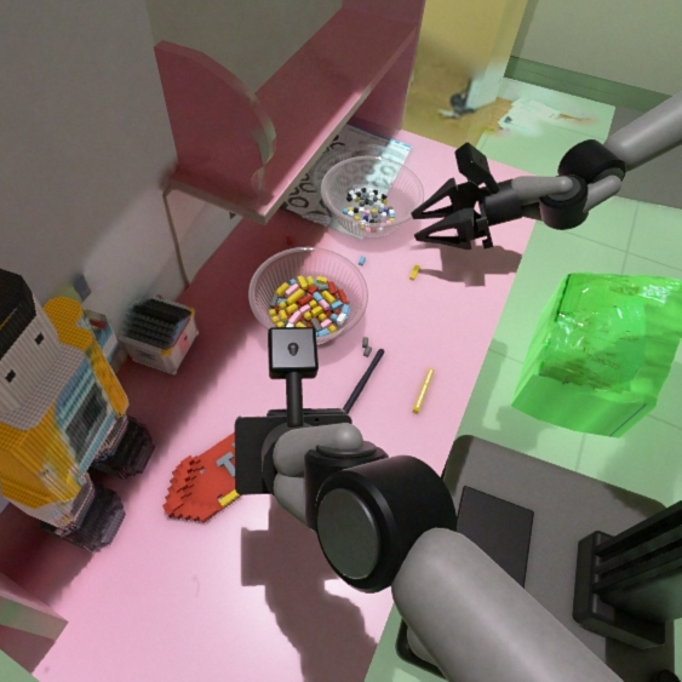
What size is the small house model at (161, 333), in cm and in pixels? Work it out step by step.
Real span ≈ 10.1 cm
Edge pixels: (123, 320), (192, 344)
Apparent span = √((192 - 123)² + (344 - 320)²) = 73 px
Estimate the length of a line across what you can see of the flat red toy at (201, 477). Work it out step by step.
Real span ≈ 7.2 cm
Edge pixels: (190, 455), (219, 511)
Apparent span = √((219 - 190)² + (511 - 455)²) = 63 px
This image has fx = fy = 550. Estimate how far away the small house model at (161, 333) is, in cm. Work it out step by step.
Distance = focal length · real span / apparent span = 550 · 10.1 / 73 = 76.1 cm
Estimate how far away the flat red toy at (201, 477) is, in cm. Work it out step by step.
Distance = focal length · real span / apparent span = 550 · 7.2 / 63 = 62.9 cm
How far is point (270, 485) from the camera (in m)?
0.422
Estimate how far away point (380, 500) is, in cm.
28.3
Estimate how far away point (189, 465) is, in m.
0.644
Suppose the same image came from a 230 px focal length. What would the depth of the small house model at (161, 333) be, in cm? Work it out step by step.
Distance = focal length · real span / apparent span = 230 · 10.1 / 73 = 31.8 cm
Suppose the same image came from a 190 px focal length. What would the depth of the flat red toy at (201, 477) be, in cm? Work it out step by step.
Distance = focal length · real span / apparent span = 190 · 7.2 / 63 = 21.7 cm
